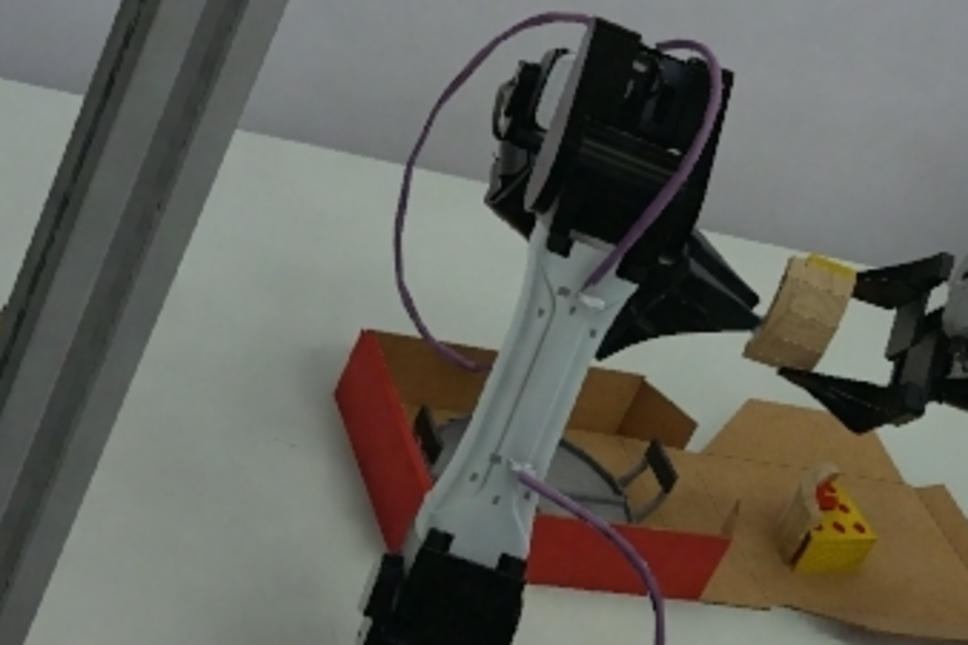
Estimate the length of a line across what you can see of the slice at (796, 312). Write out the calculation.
True size ≈ 5.3 cm
Endpoints: (773, 301), (835, 332)
Size in pixels = √((835 − 773)² + (332 − 301)²) = 69 px
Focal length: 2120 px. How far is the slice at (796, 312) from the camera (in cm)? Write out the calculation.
Depth = focal length × true size ÷ size in pixels = 2120 × 5.3 ÷ 69 = 162.8 cm
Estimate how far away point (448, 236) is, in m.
1.890
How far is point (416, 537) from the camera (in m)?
1.228
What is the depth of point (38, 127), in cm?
173.9
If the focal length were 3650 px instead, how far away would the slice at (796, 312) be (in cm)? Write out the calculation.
Depth = focal length × true size ÷ size in pixels = 3650 × 5.3 ÷ 69 = 280.4 cm
